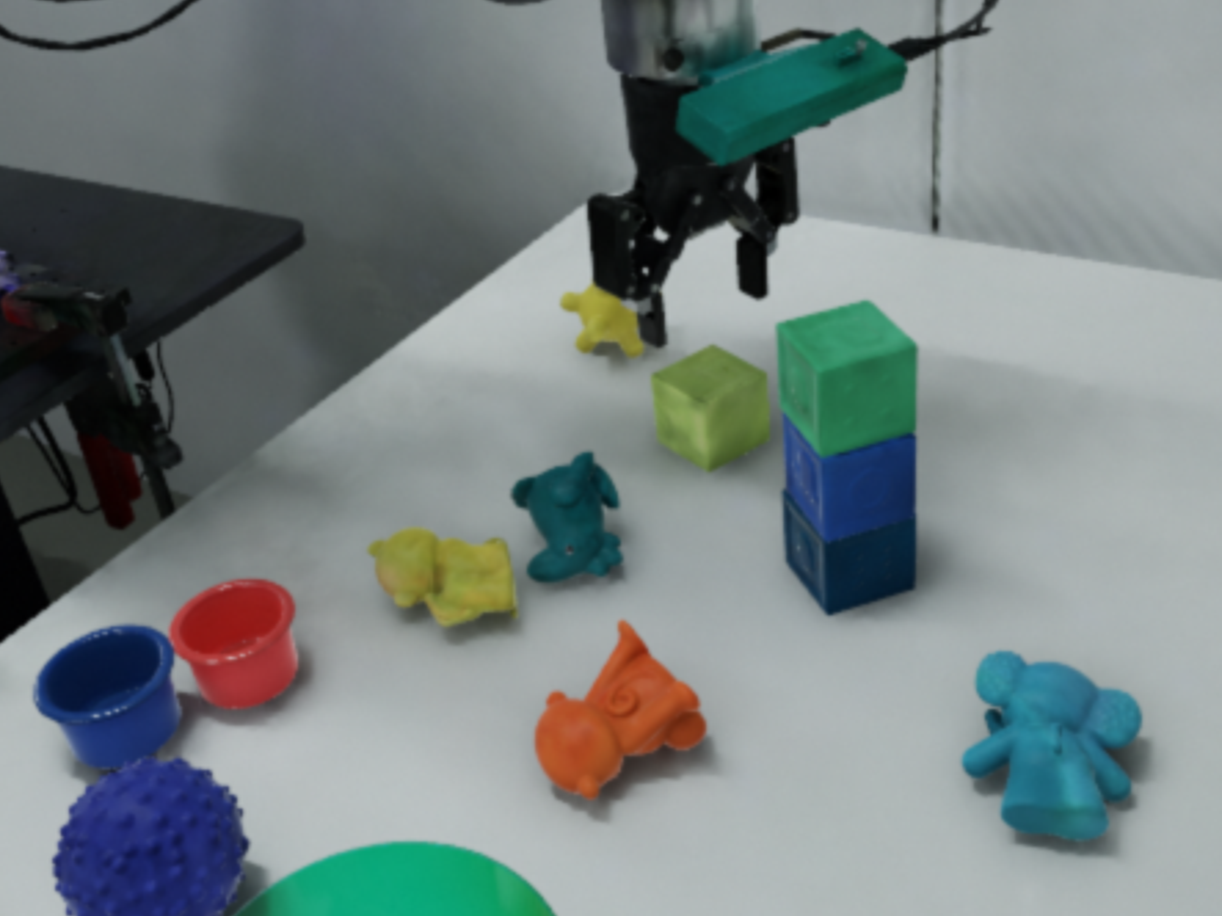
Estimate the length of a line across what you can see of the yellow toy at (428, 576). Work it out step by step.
Physical span ≈ 8.0 cm
Edges: (378, 581), (512, 568)
Span in the image = sqrt((512 - 378)^2 + (581 - 568)^2) = 135 px
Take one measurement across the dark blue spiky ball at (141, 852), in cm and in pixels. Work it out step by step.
Physical span ≈ 8.3 cm
Edges: (60, 828), (239, 882)
Span in the image = sqrt((239 - 60)^2 + (882 - 828)^2) = 187 px
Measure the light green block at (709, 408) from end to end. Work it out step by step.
Physical span ≈ 8.4 cm
Edges: (656, 435), (766, 380)
Span in the image = sqrt((766 - 656)^2 + (435 - 380)^2) = 123 px
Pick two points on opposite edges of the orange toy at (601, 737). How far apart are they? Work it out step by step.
Physical span ≈ 7.8 cm
Edges: (557, 783), (669, 670)
Span in the image = sqrt((669 - 557)^2 + (783 - 670)^2) = 159 px
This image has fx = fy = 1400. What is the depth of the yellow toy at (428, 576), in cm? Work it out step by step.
Depth = focal length * physical span / span in the image = 1400 * 8.0 / 135 = 83.0 cm
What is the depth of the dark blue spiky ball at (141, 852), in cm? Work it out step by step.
Depth = focal length * physical span / span in the image = 1400 * 8.3 / 187 = 62.1 cm
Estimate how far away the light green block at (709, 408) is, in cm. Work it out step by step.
Depth = focal length * physical span / span in the image = 1400 * 8.4 / 123 = 95.6 cm
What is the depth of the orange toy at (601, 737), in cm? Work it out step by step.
Depth = focal length * physical span / span in the image = 1400 * 7.8 / 159 = 68.7 cm
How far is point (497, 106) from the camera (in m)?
1.35
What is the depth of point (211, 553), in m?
0.91
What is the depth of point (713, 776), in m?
0.69
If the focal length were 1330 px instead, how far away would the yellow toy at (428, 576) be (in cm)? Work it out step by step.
Depth = focal length * physical span / span in the image = 1330 * 8.0 / 135 = 78.8 cm
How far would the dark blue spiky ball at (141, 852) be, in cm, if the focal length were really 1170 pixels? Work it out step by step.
Depth = focal length * physical span / span in the image = 1170 * 8.3 / 187 = 51.9 cm
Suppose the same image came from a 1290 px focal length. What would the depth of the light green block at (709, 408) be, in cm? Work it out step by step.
Depth = focal length * physical span / span in the image = 1290 * 8.4 / 123 = 88.1 cm
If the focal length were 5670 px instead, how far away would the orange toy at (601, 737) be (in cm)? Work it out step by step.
Depth = focal length * physical span / span in the image = 5670 * 7.8 / 159 = 278.2 cm
